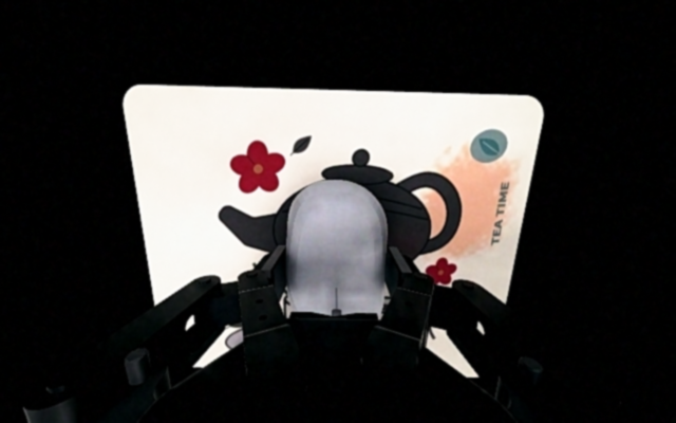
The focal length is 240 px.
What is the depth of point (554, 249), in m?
0.17
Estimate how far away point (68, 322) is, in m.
0.18
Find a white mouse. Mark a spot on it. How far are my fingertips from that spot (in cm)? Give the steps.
Where the fingertips would meet: at (337, 262), depth ≈ 15.1 cm
White mouse: at (337, 257), depth ≈ 12.5 cm
Ahead = object depth − fingertip depth = 12.5 − 15.1 = -2.6 cm
Right of the fingertips ≈ 0.0 cm
Down from the fingertips ≈ -0.8 cm
Straight-line distance = √(ahead² + right² + down²) = √((-2.6)² + 0.0² + (-0.8)²) = 2.7 cm
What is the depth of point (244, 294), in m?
0.08
